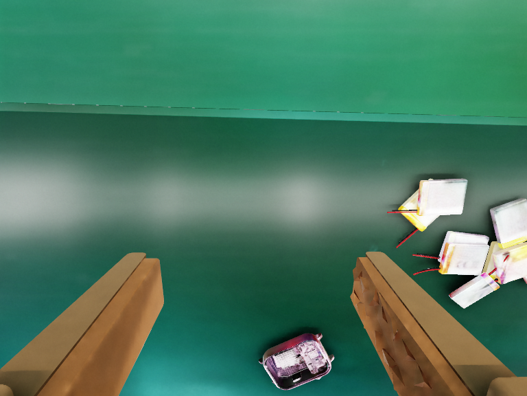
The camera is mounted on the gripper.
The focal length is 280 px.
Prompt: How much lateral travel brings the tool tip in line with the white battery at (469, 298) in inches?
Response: right by 5.6

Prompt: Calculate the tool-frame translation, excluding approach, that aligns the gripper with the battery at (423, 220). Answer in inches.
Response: right by 4.1 and down by 1.1

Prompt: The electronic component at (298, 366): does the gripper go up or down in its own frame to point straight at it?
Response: down

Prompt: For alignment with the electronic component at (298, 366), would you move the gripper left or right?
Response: right

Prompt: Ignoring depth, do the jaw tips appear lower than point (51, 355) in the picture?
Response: no

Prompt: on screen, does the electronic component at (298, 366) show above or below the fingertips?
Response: below

